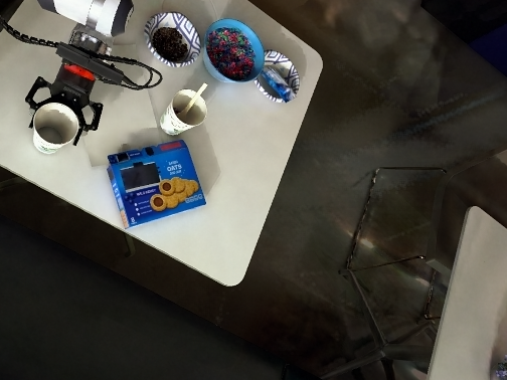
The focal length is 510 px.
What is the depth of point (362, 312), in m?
2.34
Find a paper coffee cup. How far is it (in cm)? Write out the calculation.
Pixel: (59, 133)
Opposite edges: (56, 102), (56, 151)
Size in the image = 151 − 102 = 49 px
Actual size ≈ 10.6 cm
Depth = focal length × actual size / size in the image = 510 × 10.6 / 49 = 110.3 cm
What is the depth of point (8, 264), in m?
1.27
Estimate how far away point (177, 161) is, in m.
1.20
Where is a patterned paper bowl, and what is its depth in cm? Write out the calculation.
Pixel: (176, 20)
Opposite edges: (150, 16), (195, 60)
Size in the image = √((195 − 150)² + (60 − 16)²) = 63 px
Actual size ≈ 15.1 cm
Depth = focal length × actual size / size in the image = 510 × 15.1 / 63 = 122.2 cm
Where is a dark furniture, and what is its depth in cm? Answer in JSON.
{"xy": [503, 173], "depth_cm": 207.9}
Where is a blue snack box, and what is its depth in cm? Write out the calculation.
Pixel: (153, 175)
Opposite edges: (113, 193), (195, 168)
Size in the image = √((195 − 113)² + (193 − 168)²) = 86 px
Actual size ≈ 20.3 cm
Depth = focal length × actual size / size in the image = 510 × 20.3 / 86 = 120.4 cm
